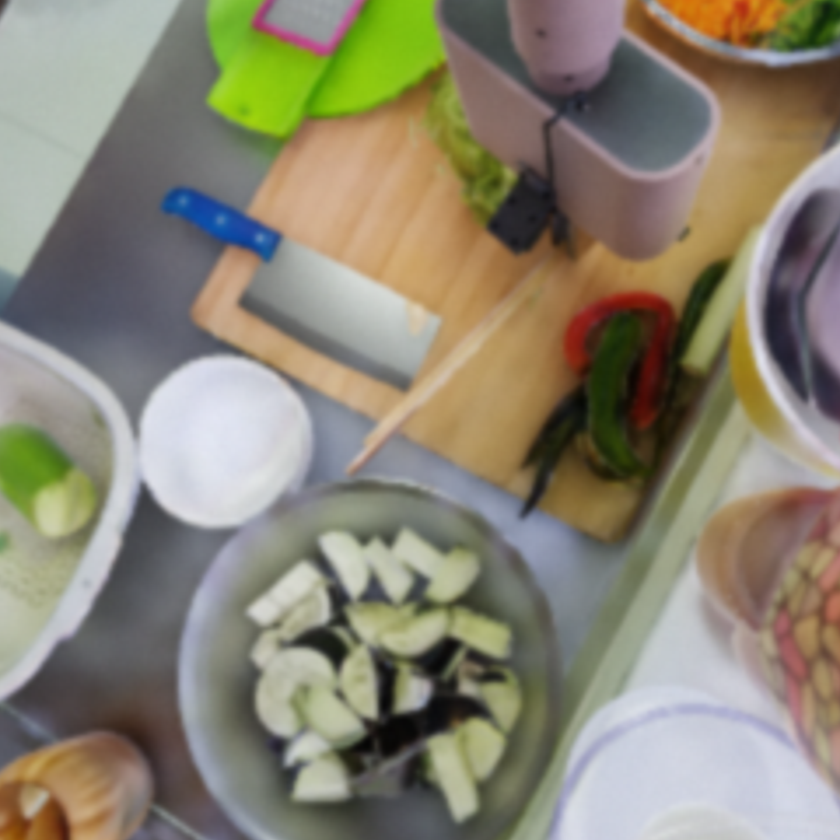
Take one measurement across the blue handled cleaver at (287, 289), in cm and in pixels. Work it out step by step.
Real size ≈ 7.0 cm
Edge pixels: (269, 325), (309, 248)
Apparent size = √((309 − 269)² + (325 − 248)²) = 87 px
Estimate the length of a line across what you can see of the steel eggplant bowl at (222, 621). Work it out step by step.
Real size ≈ 26.7 cm
Edge pixels: (178, 680), (562, 680)
Apparent size = 562 − 178 = 384 px
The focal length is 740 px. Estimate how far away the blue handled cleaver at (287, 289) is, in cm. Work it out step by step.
Distance from the camera = focal length × real size / apparent size = 740 × 7.0 / 87 = 59.5 cm
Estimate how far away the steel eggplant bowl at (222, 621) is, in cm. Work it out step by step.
Distance from the camera = focal length × real size / apparent size = 740 × 26.7 / 384 = 51.5 cm
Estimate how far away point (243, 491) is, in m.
0.585
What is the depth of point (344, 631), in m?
0.556
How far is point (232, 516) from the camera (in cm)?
57.1
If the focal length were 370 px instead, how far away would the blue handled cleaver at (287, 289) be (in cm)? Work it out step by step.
Distance from the camera = focal length × real size / apparent size = 370 × 7.0 / 87 = 29.8 cm
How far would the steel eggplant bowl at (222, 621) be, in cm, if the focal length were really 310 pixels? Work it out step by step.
Distance from the camera = focal length × real size / apparent size = 310 × 26.7 / 384 = 21.6 cm
